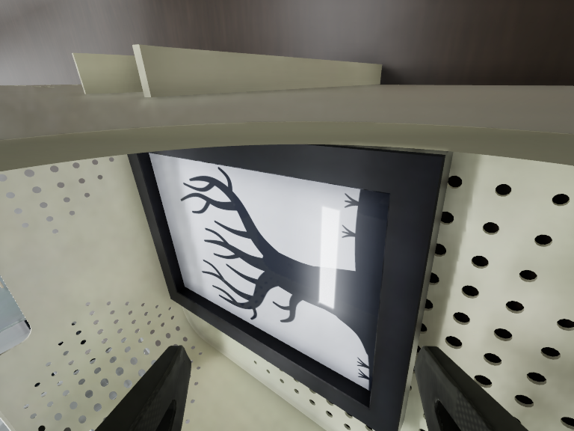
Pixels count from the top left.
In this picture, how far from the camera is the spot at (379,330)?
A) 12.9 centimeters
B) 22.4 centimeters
A
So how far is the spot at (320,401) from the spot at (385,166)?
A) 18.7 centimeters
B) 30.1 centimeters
A
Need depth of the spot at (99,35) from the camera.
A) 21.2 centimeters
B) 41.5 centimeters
A
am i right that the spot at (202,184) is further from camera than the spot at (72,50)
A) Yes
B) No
B
